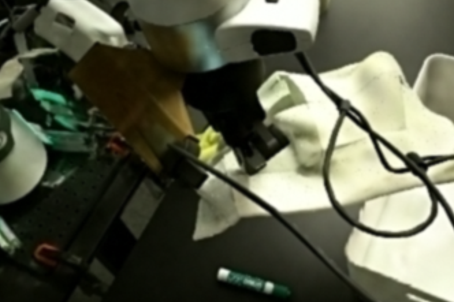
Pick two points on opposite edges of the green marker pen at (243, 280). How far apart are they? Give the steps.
Real size: about 9.0 cm
Edges: (218, 273), (271, 288)
Size in pixels = sqrt((271 - 218)^2 + (288 - 273)^2) = 55 px
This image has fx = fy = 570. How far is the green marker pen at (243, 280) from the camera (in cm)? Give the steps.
Depth = focal length * real size / size in pixels = 570 * 9.0 / 55 = 93.3 cm
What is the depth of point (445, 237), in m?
0.93
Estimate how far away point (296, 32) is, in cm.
38.6
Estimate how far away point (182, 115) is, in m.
0.39
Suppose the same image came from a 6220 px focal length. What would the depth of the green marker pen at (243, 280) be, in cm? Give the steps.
Depth = focal length * real size / size in pixels = 6220 * 9.0 / 55 = 1017.8 cm
